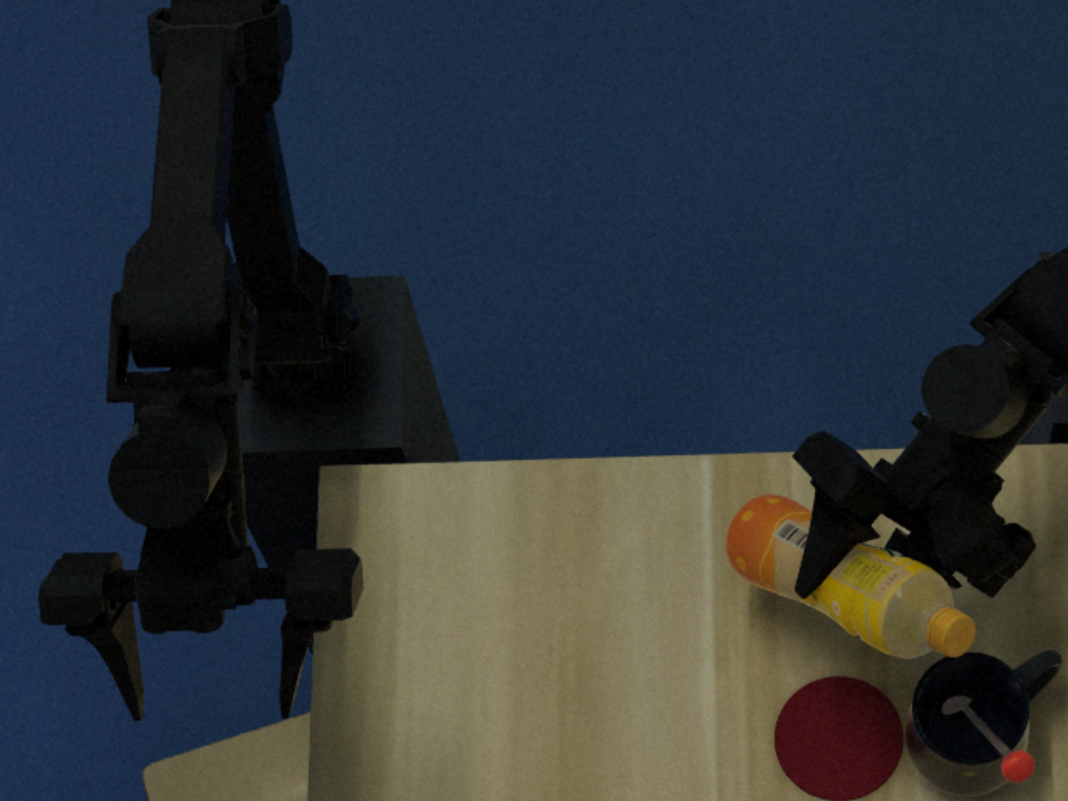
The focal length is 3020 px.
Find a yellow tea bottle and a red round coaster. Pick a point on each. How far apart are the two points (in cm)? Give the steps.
Yellow tea bottle: at (861, 593), depth ≈ 199.5 cm
Red round coaster: at (828, 752), depth ≈ 212.6 cm
Gap in the image plane ≈ 12.1 cm
Depth gap = 212.6 - 199.5 = 13.1 cm
Distance = sqrt(gap in the image plane^2 + depth gap^2) = sqrt(12.1^2 + 13.1^2) = 17.8 cm
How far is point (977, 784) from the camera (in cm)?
208.1
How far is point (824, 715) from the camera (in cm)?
213.6
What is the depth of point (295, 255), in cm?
208.7
